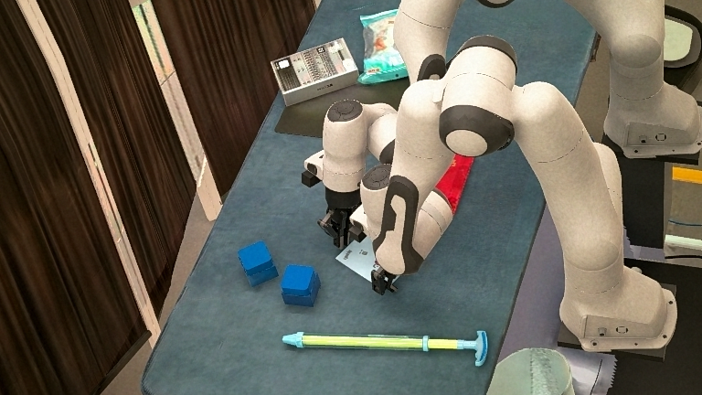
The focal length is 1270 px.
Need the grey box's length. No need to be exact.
0.2 meters
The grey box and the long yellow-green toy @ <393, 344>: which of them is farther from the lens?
the grey box
